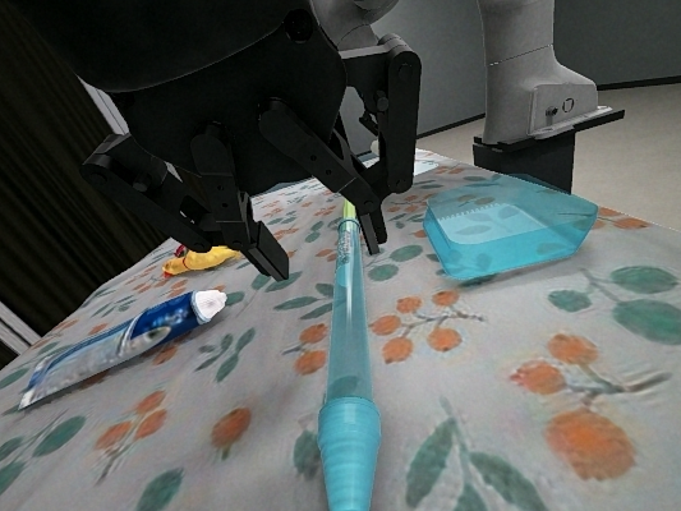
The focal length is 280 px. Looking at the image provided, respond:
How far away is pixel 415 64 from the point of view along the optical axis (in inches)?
3.72

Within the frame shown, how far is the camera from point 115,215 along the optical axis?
90.2 cm

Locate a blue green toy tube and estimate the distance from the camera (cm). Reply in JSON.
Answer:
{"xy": [349, 472], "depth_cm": 11.4}

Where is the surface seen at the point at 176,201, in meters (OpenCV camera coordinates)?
(-0.078, -0.026, 0.140)

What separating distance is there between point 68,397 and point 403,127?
14.49 inches

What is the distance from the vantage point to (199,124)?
0.342 feet

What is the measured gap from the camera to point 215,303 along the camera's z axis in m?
0.299

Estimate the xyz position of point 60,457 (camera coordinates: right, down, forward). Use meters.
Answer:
(-0.197, 0.144, 0.212)

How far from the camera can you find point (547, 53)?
1.489ft

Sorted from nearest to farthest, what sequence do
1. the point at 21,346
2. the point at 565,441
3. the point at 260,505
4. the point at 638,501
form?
the point at 638,501 → the point at 565,441 → the point at 260,505 → the point at 21,346

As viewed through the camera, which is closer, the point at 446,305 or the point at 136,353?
the point at 446,305

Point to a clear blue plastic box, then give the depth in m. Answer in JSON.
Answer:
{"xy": [523, 222], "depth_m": 0.275}

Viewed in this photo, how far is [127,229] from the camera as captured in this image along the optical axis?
925 millimetres

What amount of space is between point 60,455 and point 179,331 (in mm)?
111

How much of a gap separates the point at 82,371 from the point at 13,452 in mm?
64

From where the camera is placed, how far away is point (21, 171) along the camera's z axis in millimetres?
733

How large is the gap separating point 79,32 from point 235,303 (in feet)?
0.945

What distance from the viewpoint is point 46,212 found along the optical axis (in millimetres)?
764

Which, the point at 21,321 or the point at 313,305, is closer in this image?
the point at 313,305
